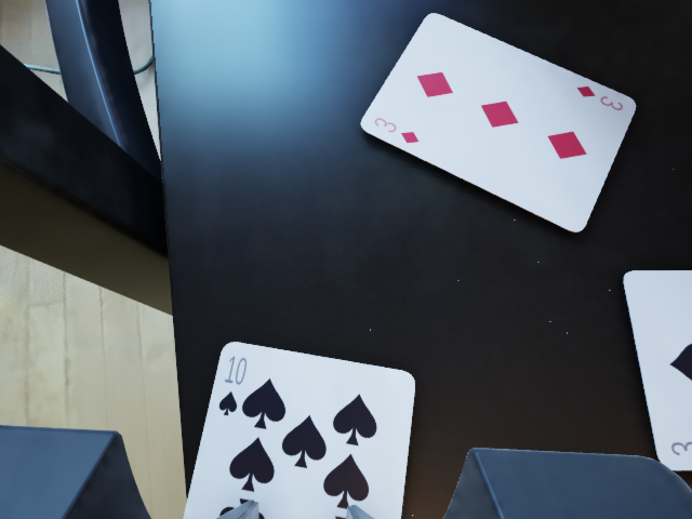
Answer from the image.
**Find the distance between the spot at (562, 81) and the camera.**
0.207 m

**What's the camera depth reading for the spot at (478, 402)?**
0.170 m

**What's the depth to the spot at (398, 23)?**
0.216 m

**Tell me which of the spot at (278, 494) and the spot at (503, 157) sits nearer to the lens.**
the spot at (278, 494)

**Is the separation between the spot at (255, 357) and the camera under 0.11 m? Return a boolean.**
false

